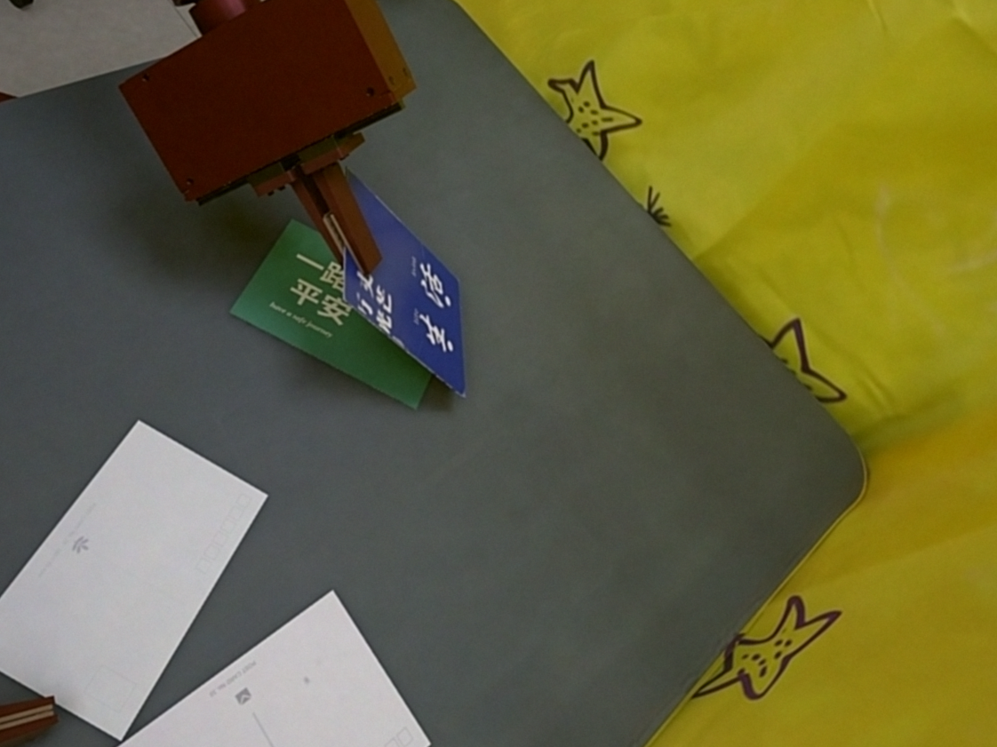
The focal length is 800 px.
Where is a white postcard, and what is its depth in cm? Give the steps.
Pixel: (145, 497)
Edge pixels: (50, 533), (193, 619)
Size in pixels = sqrt((193 - 50)^2 + (619 - 533)^2) = 167 px
Real size ≈ 9.2 cm
Depth = focal length * real size / size in pixels = 800 * 9.2 / 167 = 44.1 cm
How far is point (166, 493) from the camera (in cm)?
47.1
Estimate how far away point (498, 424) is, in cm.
56.2
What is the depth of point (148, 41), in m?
1.608
